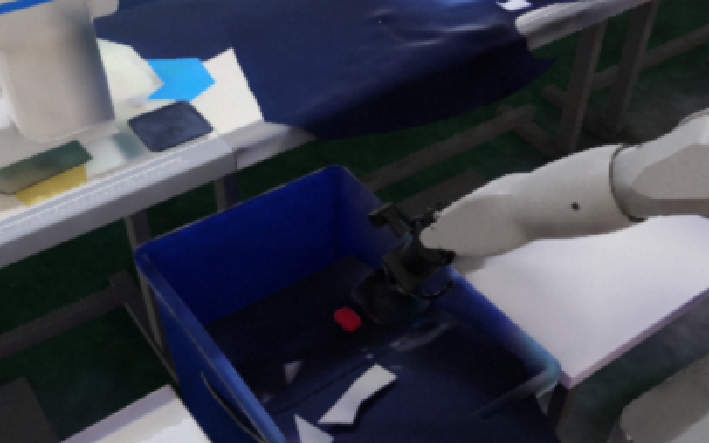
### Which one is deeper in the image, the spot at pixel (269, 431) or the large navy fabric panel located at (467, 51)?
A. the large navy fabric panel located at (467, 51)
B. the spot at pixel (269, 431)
A

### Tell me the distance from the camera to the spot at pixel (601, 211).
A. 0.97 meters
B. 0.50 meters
A

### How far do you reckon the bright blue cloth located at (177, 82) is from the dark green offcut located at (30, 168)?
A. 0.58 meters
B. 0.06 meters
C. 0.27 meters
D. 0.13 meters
C

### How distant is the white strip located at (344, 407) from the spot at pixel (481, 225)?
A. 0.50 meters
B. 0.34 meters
B

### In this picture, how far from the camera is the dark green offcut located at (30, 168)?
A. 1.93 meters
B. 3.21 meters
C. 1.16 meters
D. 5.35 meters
C

